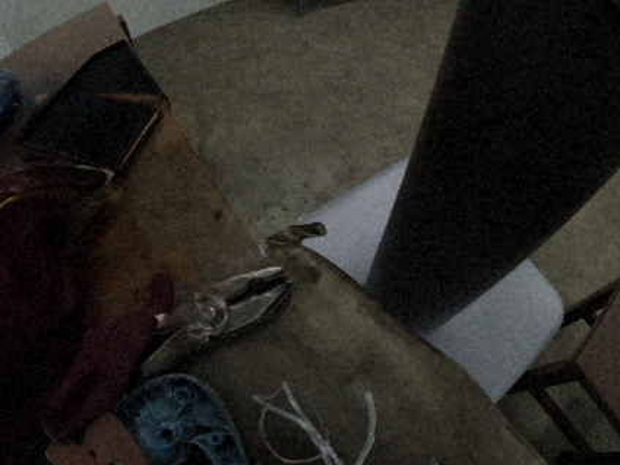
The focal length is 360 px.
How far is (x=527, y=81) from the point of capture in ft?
0.39

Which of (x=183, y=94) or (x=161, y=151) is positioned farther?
(x=183, y=94)

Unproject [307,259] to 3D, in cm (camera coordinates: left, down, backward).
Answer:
(0.2, 2.2, -29.1)

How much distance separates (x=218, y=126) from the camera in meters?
1.13

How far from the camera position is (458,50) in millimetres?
150

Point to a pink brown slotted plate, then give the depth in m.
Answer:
(123, 452), 0.196 m

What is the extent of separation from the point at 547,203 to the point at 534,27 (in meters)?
0.10

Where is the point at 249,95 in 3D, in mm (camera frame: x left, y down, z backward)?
(217, -477, -1195)

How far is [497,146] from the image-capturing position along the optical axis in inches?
6.05

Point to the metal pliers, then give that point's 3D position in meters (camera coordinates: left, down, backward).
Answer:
(209,316), at (0.075, 0.063, -0.258)

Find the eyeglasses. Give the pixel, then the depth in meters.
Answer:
(293, 424), 0.237 meters

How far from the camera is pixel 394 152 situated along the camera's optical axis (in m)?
1.07

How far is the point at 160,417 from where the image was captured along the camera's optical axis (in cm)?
23.5

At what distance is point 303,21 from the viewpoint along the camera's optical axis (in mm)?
1444

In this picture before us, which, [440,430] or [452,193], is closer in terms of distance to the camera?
[452,193]

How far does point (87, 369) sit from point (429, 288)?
28.2 cm

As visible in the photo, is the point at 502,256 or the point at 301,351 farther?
the point at 301,351

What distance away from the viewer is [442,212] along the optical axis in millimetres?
221

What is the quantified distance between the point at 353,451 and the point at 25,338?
0.25 meters

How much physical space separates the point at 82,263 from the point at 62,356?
4.12 inches

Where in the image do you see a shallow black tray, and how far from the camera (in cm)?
(66, 127), 37.4 cm
